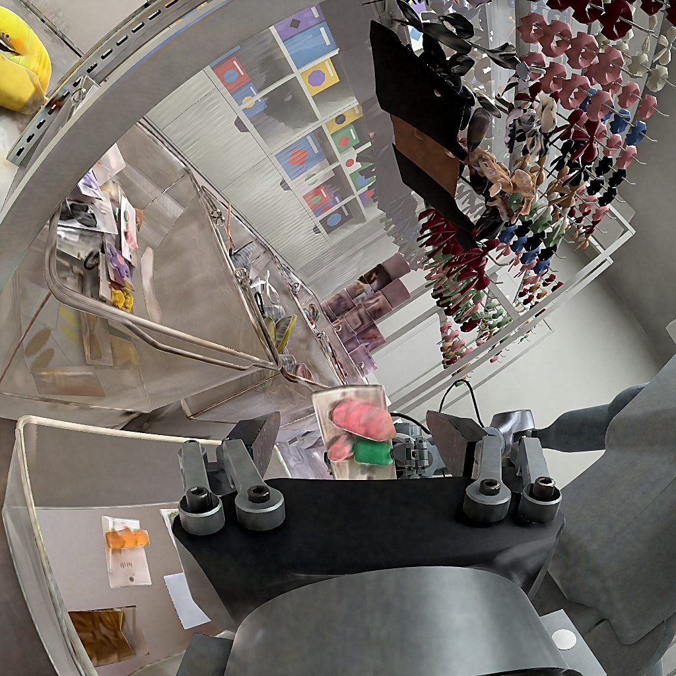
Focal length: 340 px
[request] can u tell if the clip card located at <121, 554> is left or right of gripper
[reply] left
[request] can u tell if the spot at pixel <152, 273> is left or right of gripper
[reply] left
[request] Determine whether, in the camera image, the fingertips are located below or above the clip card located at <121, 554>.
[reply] Above.
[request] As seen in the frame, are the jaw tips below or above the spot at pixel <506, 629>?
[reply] Above.
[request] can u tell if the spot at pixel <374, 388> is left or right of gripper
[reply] right
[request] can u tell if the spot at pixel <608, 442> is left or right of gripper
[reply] right
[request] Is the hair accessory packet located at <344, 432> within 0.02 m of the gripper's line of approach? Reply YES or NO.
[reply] NO.
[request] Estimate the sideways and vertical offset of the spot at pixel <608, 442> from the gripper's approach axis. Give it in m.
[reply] 0.348 to the right, then 0.112 down
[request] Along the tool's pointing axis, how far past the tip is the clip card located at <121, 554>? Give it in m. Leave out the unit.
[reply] 0.082
